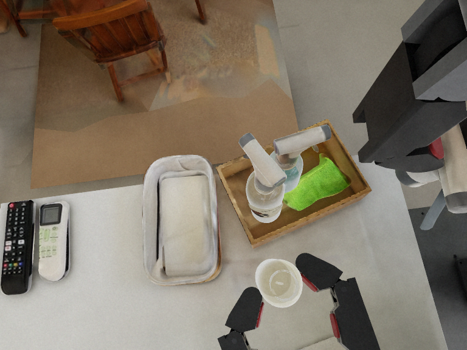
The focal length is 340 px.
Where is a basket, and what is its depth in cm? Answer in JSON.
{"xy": [149, 257], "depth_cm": 59.0}
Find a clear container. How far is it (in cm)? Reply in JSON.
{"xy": [276, 287], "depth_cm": 37.7}
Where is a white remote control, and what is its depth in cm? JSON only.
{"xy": [51, 236], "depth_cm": 65.0}
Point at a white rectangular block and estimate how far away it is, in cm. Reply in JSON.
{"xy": [182, 201], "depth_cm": 64.6}
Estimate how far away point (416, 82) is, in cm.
16.3
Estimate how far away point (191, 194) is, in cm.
64.7
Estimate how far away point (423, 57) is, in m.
0.165
